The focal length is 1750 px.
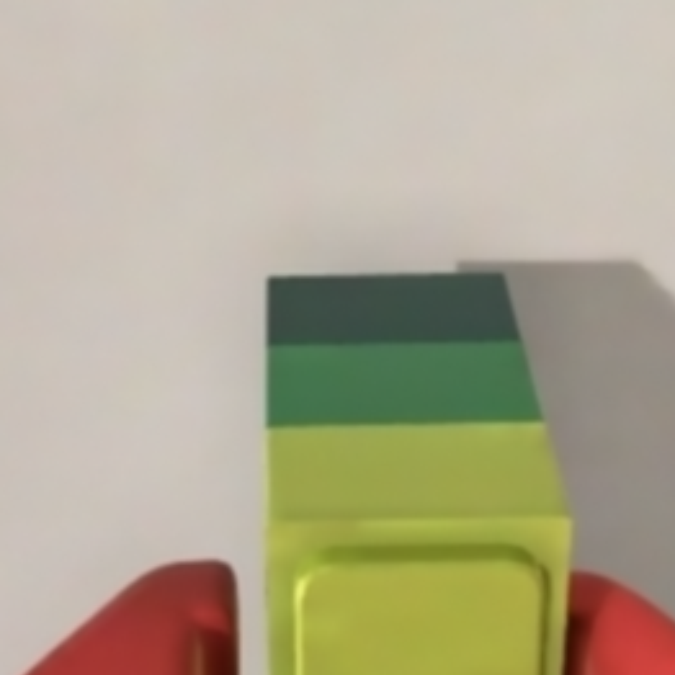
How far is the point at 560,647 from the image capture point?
9.4cm

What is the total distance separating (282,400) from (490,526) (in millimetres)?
16

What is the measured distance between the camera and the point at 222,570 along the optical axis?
106mm

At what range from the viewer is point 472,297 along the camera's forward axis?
0.368 feet

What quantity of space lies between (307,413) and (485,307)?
0.02 m

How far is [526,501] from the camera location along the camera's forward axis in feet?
0.30

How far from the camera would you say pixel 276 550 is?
91 millimetres

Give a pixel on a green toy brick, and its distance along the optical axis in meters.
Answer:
(377, 560), 0.090 meters

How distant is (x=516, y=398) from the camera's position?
0.10 m

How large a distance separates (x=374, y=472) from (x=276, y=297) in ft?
0.07

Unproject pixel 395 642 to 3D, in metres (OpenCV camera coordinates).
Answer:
(0.003, 0.016, 0.091)

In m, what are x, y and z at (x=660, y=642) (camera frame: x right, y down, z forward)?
(0.018, 0.017, 0.098)

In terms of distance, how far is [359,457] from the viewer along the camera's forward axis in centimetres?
9.5

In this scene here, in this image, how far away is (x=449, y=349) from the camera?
0.348ft
